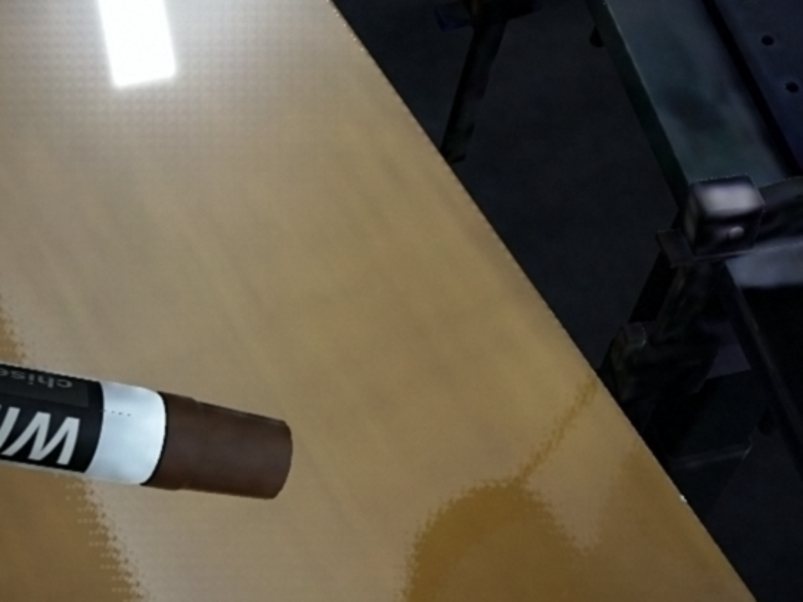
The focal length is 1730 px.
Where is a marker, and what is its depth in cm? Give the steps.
Pixel: (98, 420)
Edge pixels: (10, 465), (28, 366)
Span in the image = sqrt((28 - 10)**2 + (465 - 366)**2) = 101 px
Actual span ~ 1.8 cm
Depth = focal length * actual span / span in the image = 1730 * 1.8 / 101 = 30.8 cm
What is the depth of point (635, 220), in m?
1.596
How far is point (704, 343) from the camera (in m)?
0.701
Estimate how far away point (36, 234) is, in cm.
55.9
